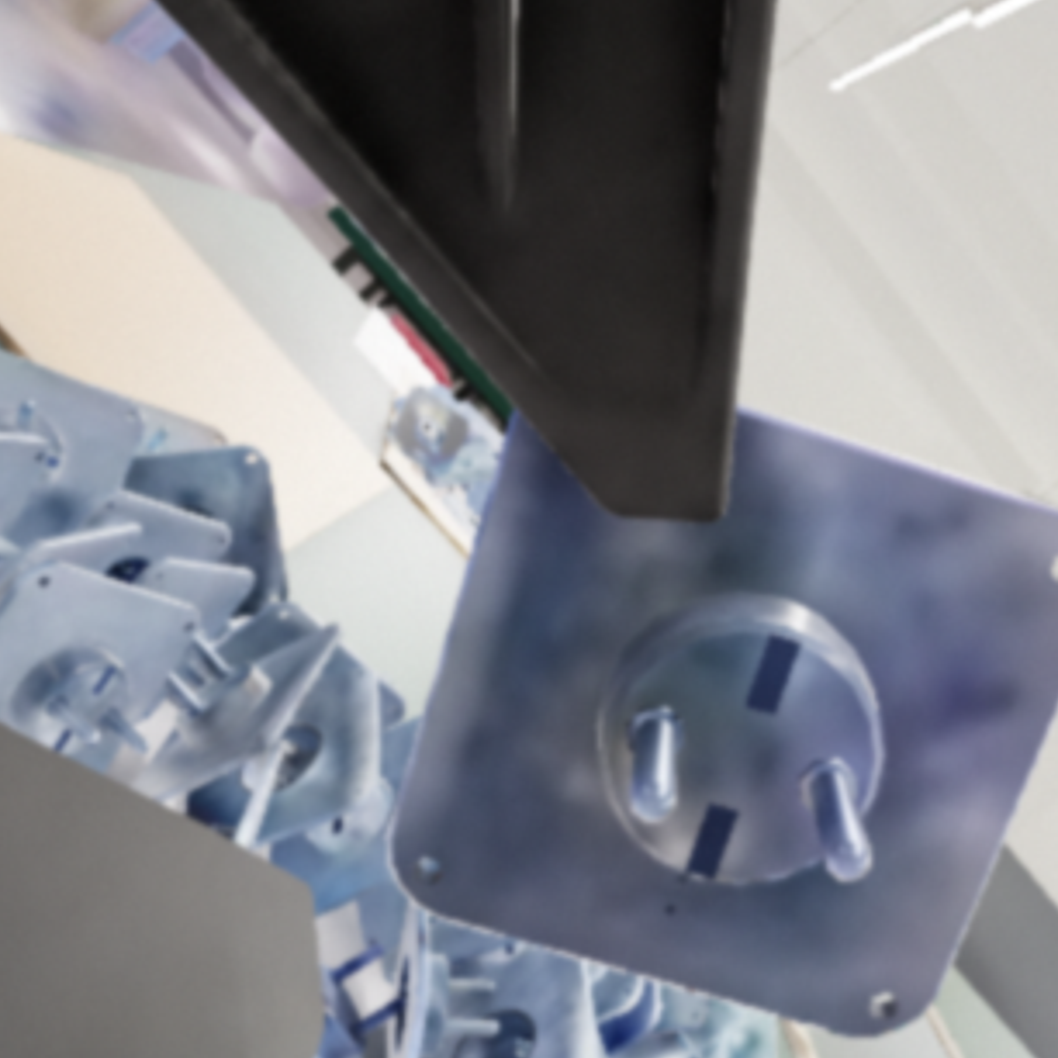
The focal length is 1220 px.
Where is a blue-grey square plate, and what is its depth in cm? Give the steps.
Location: (748, 841)
Endpoints: (449, 619), (1026, 790)
Apparent size = sqrt((1026 - 449)^2 + (790 - 619)^2) = 602 px
True size: about 6.5 cm
Distance from the camera = focal length * true size / apparent size = 1220 * 6.5 / 602 = 13.2 cm
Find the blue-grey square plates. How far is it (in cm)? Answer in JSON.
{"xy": [423, 427], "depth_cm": 109.3}
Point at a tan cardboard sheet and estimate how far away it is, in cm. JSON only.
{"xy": [84, 319], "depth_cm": 62.9}
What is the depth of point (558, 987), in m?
0.380
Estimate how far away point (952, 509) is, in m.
0.126
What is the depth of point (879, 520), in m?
0.126
